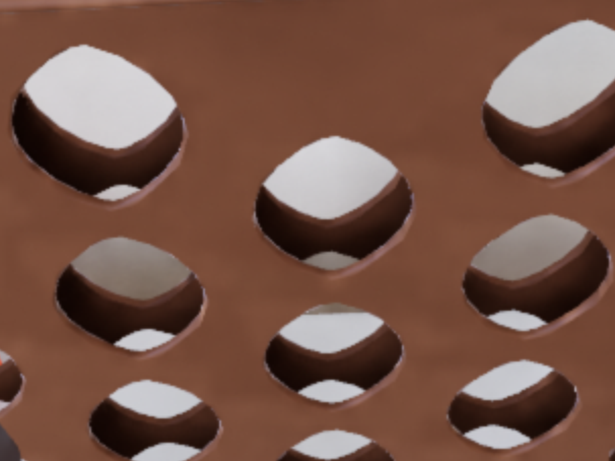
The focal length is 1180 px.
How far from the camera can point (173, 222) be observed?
0.182 meters

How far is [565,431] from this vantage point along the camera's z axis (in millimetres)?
232

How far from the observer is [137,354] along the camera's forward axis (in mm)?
208

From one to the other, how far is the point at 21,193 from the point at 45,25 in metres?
0.032

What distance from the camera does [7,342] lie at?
20.2cm

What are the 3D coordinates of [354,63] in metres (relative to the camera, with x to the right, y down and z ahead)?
(0.006, -0.023, 0.161)

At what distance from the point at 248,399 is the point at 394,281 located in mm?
40

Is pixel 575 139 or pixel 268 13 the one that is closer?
pixel 268 13

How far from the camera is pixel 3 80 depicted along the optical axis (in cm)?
15.9

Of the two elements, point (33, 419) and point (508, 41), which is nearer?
point (508, 41)

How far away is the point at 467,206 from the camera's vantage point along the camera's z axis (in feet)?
0.602

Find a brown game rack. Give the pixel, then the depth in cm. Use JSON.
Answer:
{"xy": [232, 37], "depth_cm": 15.6}

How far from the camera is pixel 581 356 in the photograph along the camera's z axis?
0.703 ft

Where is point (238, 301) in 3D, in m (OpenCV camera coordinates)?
(-0.012, 0.012, 0.197)

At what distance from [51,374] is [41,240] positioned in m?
0.035

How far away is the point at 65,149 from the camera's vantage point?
18.5 centimetres

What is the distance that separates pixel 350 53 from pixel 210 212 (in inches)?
1.44
